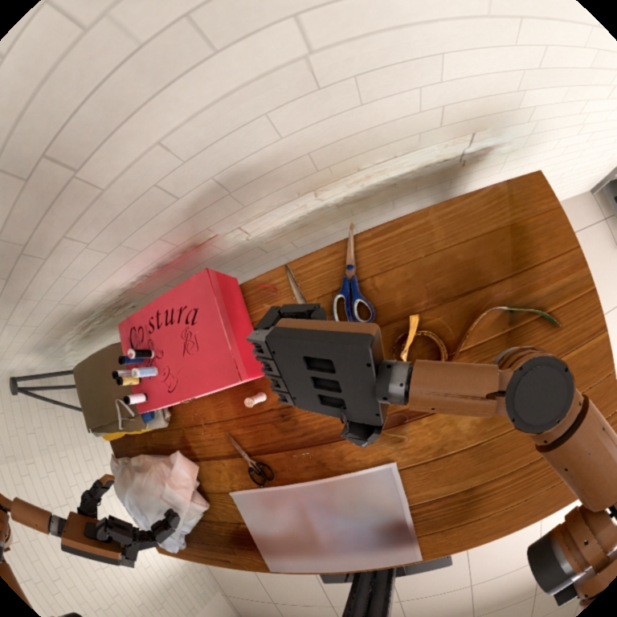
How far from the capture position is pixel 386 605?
46.6cm

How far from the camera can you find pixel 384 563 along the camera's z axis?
425 mm

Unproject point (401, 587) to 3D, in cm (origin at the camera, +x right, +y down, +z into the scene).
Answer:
(54.8, 164.9, 100.8)

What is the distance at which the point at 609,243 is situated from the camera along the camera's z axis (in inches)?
33.76

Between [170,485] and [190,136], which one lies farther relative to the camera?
[170,485]

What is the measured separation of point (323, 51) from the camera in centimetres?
21.6

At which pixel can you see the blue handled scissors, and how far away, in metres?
(349, 276), 0.506 metres

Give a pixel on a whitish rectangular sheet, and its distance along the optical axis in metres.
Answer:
(368, 539), 0.445 metres

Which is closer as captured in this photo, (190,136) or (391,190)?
(190,136)

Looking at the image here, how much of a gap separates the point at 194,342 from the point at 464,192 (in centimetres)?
78.8

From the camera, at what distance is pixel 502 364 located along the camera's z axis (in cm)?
25.1

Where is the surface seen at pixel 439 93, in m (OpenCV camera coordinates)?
(0.195, -0.321, 0.303)

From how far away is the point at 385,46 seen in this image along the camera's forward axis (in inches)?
8.51

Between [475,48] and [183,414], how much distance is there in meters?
0.893

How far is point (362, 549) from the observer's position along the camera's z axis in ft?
1.460

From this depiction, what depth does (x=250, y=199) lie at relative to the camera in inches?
18.24

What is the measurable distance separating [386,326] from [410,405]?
25.4cm

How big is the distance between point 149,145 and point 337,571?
876mm

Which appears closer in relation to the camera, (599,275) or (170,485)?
(170,485)
